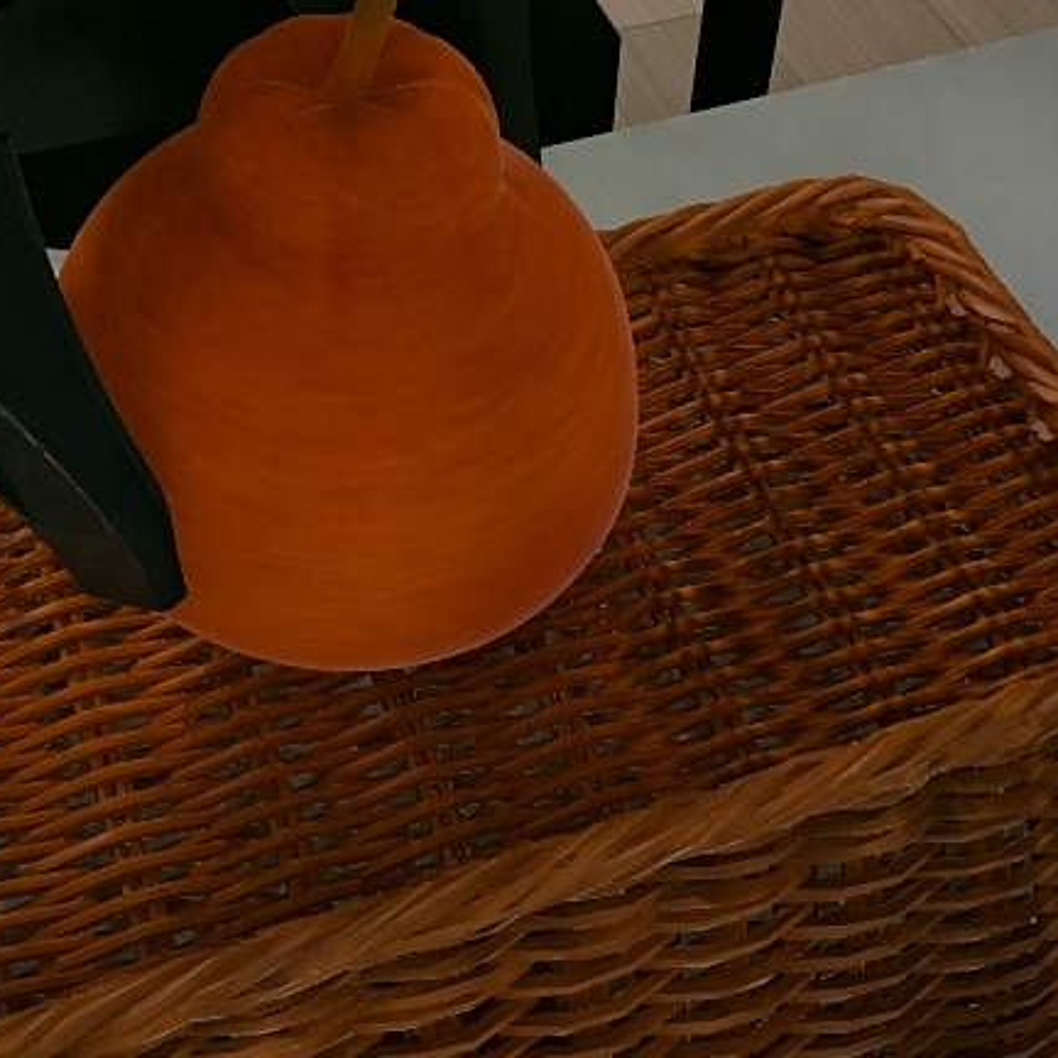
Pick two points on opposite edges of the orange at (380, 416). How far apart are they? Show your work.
True size ≈ 8.4 cm
Endpoints: (260, 34), (455, 653)
Size in the image = sqrt((455 - 260)^2 + (653 - 34)^2) = 649 px
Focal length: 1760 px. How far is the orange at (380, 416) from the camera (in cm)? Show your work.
Depth = focal length * true size / size in the image = 1760 * 8.4 / 649 = 22.8 cm
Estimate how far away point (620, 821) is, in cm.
24.7
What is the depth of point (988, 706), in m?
0.260
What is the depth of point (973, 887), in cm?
28.0
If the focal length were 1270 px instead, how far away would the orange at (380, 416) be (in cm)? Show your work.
Depth = focal length * true size / size in the image = 1270 * 8.4 / 649 = 16.4 cm
